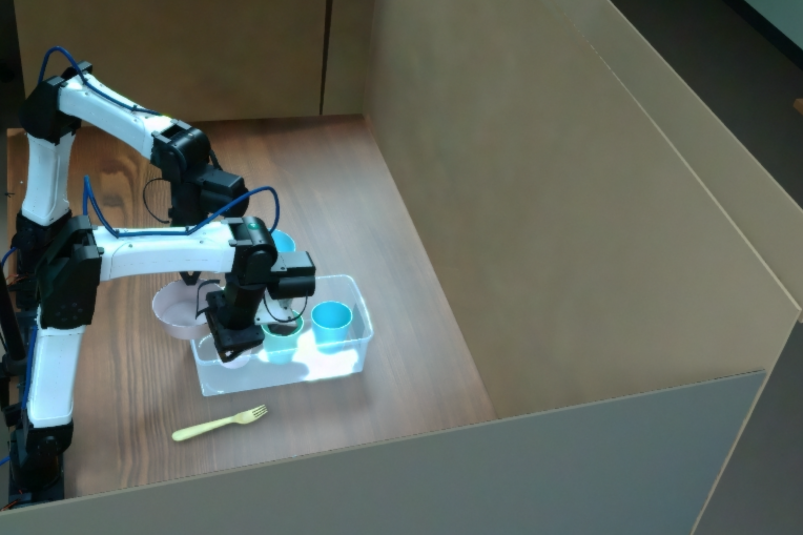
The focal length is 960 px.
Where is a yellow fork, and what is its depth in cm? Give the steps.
Position in the image: (180, 433)
Edge pixels: (172, 439), (266, 411)
Size in pixels = √((266 - 172)² + (439 - 411)²) = 98 px
Real size ≈ 15.8 cm
Depth = focal length · real size / size in pixels = 960 · 15.8 / 98 = 154.8 cm
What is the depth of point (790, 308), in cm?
96.7
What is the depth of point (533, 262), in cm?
158.7
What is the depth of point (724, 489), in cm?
270.8
